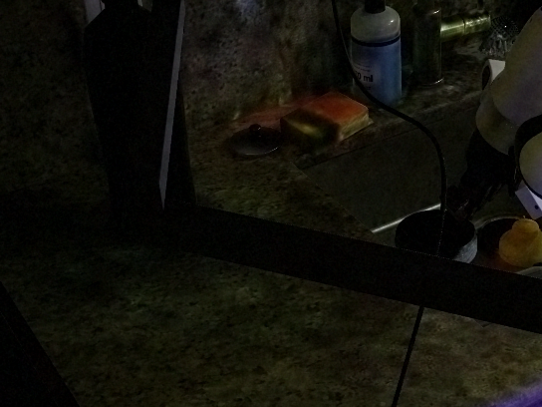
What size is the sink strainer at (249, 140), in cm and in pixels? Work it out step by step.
Real span ≈ 6.9 cm
Edge pixels: (229, 140), (283, 140)
Span in the image = 283 - 229 = 54 px
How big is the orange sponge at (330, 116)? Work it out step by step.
Real span ≈ 10.4 cm
Edge pixels: (290, 141), (357, 101)
Span in the image = √((357 - 290)² + (141 - 101)²) = 78 px
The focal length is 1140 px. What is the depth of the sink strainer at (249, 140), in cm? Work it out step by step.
Distance = focal length × real span / span in the image = 1140 × 6.9 / 54 = 145.7 cm
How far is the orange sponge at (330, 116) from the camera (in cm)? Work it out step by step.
Distance = focal length × real span / span in the image = 1140 × 10.4 / 78 = 152.0 cm
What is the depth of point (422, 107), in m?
1.507
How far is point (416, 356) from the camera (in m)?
1.096
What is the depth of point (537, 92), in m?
1.184
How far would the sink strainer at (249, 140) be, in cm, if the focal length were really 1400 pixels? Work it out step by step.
Distance = focal length × real span / span in the image = 1400 × 6.9 / 54 = 178.9 cm
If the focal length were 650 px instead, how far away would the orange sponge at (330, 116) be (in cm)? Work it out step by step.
Distance = focal length × real span / span in the image = 650 × 10.4 / 78 = 86.7 cm
